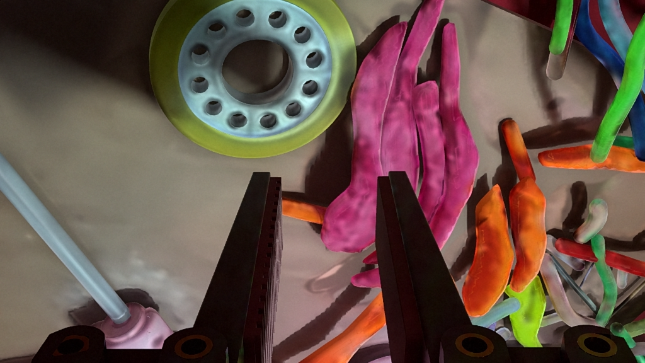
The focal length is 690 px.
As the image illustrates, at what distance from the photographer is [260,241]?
15.2cm

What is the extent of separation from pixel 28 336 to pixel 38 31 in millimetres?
137

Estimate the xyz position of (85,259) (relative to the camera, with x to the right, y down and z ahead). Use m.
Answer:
(-0.087, 0.029, 0.252)

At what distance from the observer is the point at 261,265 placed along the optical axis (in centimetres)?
14.3

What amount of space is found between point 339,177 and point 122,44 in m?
0.094

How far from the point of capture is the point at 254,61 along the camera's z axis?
22.7 centimetres

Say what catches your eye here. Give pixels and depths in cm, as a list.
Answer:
- broad pink strip (338, 231): 25.8 cm
- orange strip (528, 201): 27.0 cm
- yellow green ring (215, 123): 23.1 cm

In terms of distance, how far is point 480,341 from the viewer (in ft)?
0.365

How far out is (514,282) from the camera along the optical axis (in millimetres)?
295

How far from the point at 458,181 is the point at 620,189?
0.307ft

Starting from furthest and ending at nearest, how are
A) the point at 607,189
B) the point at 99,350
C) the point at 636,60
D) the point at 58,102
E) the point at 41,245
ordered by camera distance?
the point at 607,189, the point at 41,245, the point at 58,102, the point at 636,60, the point at 99,350

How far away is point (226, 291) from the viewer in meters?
0.132

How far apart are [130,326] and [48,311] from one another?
39mm

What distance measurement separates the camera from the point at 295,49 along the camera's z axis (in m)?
0.220

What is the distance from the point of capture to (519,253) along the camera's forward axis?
28.4cm

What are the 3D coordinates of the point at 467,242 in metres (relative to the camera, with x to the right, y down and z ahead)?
(0.063, 0.027, 0.299)

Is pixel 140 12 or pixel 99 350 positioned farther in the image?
pixel 140 12

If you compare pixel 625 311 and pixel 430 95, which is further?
pixel 625 311
